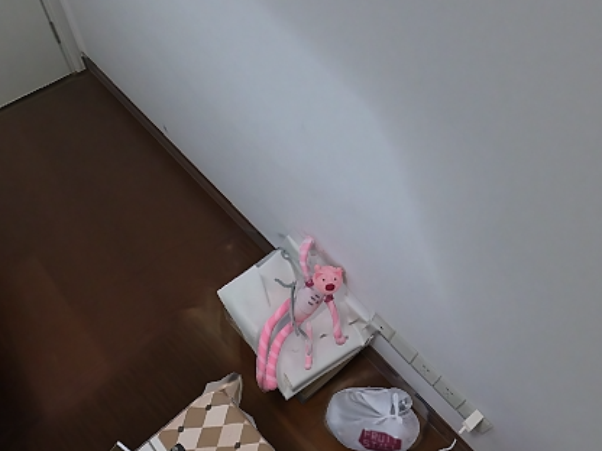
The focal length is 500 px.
Q: Could you tell me how far apart the pink plush toy near [321, 278] and the white plastic bag near [389, 419] really are, in cm? No need to be exact.
A: approximately 47 cm
Q: I'd like the distance from the camera to the white plastic bag near [389, 419]. Measure in cm. No need to be exact.
A: approximately 150 cm
Q: Point [352, 334] — depth, in cm? No need to be exact.
A: approximately 164 cm
